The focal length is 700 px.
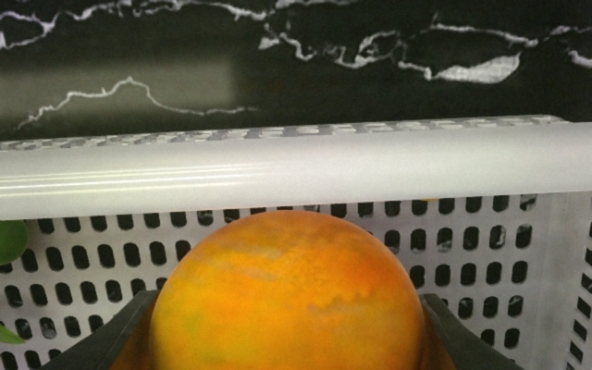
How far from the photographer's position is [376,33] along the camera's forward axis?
0.22 metres

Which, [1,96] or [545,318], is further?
[545,318]

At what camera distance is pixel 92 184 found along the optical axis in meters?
0.13

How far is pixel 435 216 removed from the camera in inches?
9.78

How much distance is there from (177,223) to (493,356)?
0.13 meters

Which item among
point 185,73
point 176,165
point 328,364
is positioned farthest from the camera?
point 185,73

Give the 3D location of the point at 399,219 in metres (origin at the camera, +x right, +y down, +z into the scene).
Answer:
(0.037, 0.012, 0.249)

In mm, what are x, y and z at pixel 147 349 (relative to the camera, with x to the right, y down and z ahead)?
(-41, 45, 193)

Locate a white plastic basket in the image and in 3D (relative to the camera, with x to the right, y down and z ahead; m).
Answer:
(489, 141), at (0.035, -0.008, 0.125)

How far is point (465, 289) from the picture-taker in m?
0.26

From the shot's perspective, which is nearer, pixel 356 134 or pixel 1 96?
pixel 356 134

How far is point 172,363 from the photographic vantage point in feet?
0.57

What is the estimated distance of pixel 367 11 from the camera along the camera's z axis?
0.22 m

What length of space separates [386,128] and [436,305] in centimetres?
5.3

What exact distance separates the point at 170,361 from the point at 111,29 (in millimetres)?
108

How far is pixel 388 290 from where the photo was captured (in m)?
0.18

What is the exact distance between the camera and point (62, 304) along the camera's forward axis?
0.872 feet

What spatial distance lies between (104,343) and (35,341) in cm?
11.9
